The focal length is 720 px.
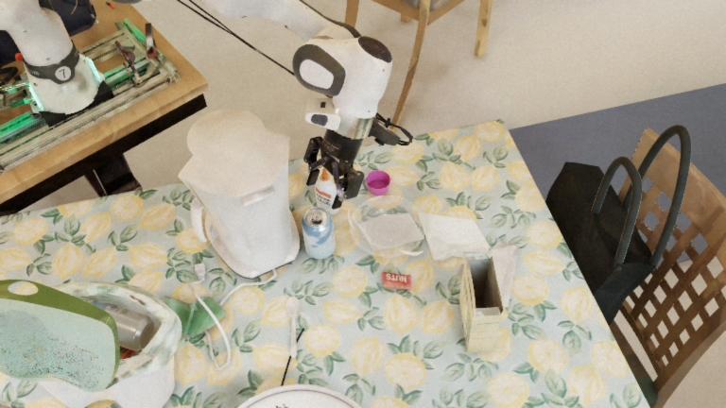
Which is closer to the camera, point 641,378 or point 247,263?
point 247,263

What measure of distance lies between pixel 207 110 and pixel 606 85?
1.650 m

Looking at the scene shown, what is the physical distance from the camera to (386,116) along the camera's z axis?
2900 millimetres

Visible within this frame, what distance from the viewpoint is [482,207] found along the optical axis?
65.57 inches

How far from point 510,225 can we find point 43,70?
3.653 feet

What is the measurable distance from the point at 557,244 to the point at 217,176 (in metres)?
0.762

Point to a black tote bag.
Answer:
(583, 195)

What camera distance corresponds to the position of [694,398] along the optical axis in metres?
2.153

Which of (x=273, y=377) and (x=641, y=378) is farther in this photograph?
(x=641, y=378)

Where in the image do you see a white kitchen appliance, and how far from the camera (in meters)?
(243, 199), 1.324 meters

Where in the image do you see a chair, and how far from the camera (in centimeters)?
(713,229), 143.8 centimeters

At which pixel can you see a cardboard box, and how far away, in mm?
(483, 306), 1504 mm

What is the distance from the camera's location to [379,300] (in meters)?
1.521

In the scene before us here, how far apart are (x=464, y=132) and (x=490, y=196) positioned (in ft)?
0.694

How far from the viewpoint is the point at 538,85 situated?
2985 millimetres

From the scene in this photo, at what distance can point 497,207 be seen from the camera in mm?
1664

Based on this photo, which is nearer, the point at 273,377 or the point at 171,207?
the point at 273,377

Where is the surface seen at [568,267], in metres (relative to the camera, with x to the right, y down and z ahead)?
(0.446, 0.138, 1.559)

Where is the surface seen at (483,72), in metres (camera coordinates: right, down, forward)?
(0.511, -0.559, 3.043)

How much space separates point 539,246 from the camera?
1594 mm

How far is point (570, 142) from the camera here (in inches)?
109.01
